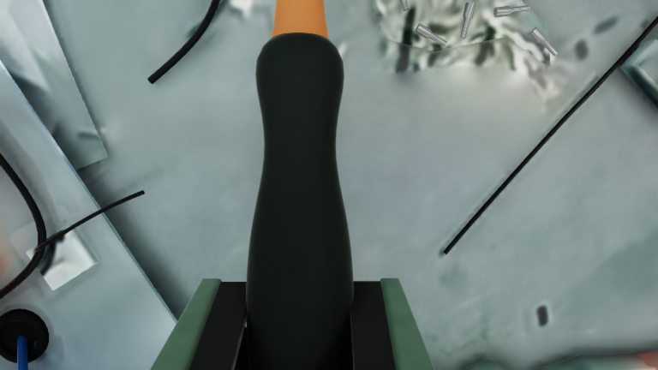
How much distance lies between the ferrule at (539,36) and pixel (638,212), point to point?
around 0.079 metres
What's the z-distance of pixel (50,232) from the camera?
around 0.159 metres
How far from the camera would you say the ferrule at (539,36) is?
around 0.157 metres
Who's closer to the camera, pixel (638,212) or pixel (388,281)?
pixel (388,281)
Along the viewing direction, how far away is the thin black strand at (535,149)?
around 0.166 metres
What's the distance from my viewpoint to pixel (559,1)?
around 0.164 metres
